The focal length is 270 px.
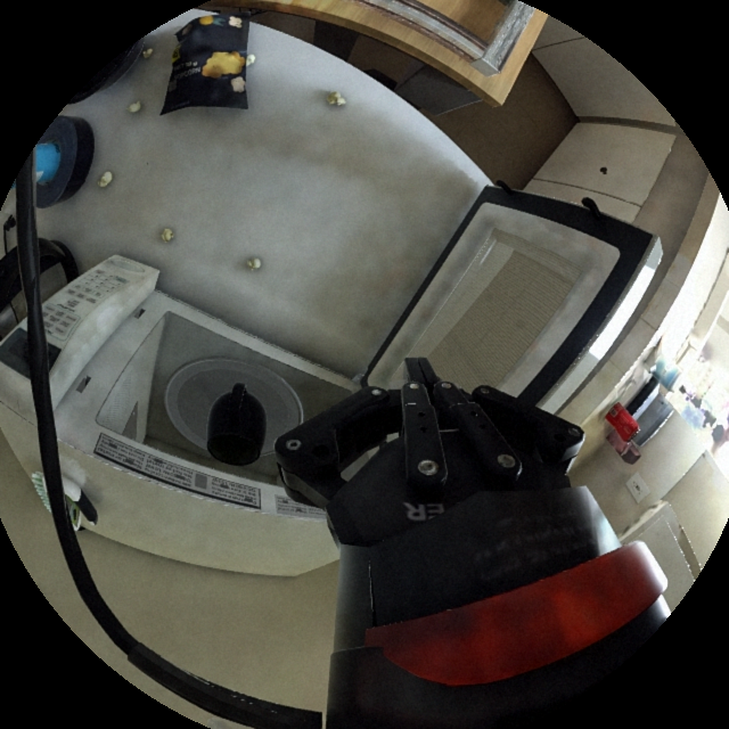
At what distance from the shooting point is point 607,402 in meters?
0.504

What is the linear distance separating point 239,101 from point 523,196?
38.4cm

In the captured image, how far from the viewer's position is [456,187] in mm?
353

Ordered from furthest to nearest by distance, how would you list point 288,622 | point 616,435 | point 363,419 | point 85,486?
point 616,435 → point 288,622 → point 85,486 → point 363,419

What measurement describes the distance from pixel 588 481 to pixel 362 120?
1.330 metres

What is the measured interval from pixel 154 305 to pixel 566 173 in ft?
4.868

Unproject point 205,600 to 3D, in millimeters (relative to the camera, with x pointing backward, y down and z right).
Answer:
(-309, 442, -297)

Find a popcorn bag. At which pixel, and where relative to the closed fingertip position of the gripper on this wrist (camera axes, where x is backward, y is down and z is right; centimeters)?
(222, 95), offset (-0.7, -33.2, -20.4)

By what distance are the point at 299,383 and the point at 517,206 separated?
0.434m

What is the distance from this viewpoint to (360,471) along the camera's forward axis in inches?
3.27

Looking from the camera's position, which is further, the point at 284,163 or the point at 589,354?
the point at 284,163

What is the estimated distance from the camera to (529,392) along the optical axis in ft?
0.715

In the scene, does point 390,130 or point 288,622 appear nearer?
point 390,130

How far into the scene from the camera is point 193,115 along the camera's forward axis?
0.678 ft

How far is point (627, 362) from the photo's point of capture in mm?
450

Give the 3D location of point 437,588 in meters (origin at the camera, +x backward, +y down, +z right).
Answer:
(-0.032, 0.035, 0.012)

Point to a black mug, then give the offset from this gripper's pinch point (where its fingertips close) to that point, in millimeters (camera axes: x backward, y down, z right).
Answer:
(227, 418), offset (-192, 76, -236)

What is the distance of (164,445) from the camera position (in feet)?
1.575

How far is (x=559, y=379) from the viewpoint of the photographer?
19.3 centimetres
